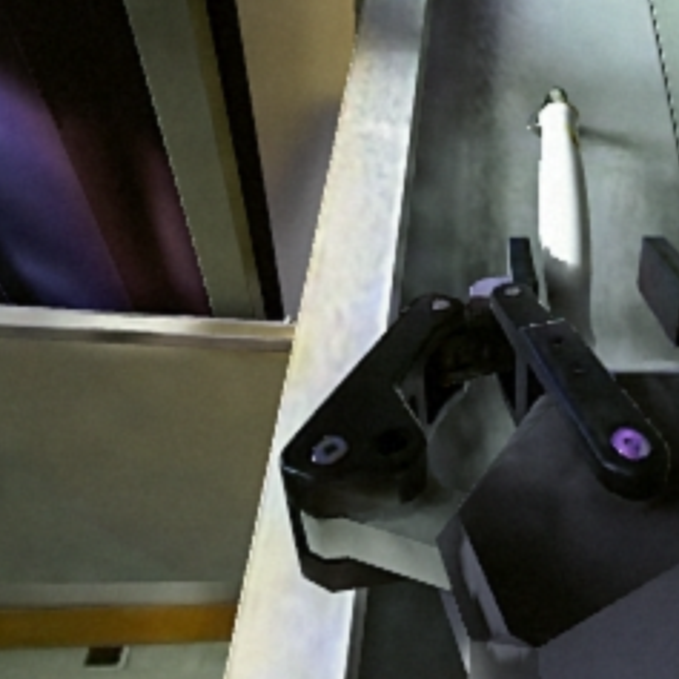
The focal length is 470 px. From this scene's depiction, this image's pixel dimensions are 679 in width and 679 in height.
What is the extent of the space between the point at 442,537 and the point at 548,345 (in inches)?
1.53

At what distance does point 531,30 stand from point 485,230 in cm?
12.5

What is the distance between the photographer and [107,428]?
0.453m

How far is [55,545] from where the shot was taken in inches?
25.74

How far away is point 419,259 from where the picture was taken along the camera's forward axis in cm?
18.5

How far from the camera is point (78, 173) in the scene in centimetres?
29.7

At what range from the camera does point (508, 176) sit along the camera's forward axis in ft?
0.613

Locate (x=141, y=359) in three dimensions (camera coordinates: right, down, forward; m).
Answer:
(-0.112, 0.000, 0.376)

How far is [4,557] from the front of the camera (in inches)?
27.10

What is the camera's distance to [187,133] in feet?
0.835

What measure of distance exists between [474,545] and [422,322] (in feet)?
0.174

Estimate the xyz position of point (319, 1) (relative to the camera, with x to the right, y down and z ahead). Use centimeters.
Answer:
(-1.5, -25.7, 32.8)

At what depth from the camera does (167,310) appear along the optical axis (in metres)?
0.390

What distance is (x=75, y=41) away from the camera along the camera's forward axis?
24.3cm

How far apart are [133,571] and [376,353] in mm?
669

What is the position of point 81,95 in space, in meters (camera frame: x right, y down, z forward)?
(-0.120, -0.128, 0.264)

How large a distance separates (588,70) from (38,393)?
419 millimetres
